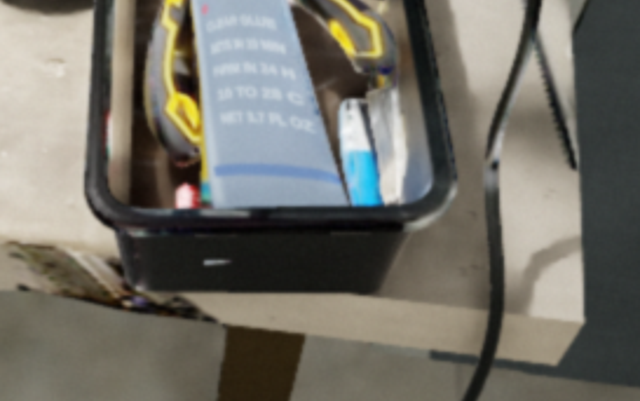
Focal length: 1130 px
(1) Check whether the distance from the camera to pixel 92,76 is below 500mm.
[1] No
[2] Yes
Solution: 2
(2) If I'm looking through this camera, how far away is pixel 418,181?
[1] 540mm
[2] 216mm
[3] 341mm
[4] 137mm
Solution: 3
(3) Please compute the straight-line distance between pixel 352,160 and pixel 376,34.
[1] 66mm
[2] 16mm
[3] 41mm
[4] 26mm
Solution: 3
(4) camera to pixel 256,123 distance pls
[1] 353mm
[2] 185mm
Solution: 1
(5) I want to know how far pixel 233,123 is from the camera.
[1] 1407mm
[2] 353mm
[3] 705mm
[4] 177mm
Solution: 2
